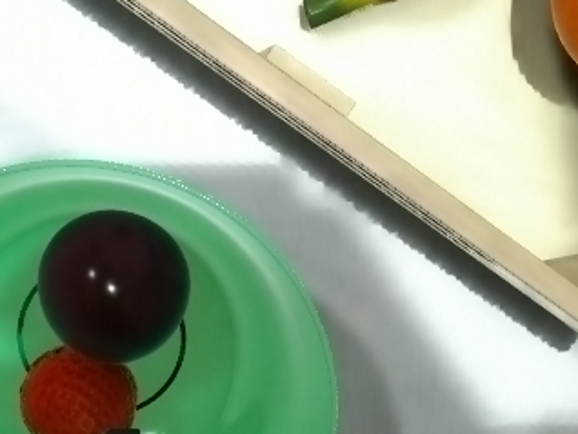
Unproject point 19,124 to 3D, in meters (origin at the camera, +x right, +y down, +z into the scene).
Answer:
(-0.100, -0.034, 0.291)

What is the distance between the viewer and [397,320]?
12.71 inches

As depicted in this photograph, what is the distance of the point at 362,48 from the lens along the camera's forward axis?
0.988ft

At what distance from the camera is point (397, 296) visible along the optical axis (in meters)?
0.321

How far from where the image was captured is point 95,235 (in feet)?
0.824

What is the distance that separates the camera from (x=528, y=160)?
316mm

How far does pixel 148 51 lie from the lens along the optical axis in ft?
0.966

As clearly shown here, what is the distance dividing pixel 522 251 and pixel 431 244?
5.5 centimetres

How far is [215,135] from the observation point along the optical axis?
302 millimetres

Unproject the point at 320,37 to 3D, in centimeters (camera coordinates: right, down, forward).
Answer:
(1.0, -6.3, 29.9)

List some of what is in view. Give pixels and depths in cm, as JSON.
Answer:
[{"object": "dark purple round fruit", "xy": [111, 267], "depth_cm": 24.6}]

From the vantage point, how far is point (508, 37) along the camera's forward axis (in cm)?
30.8
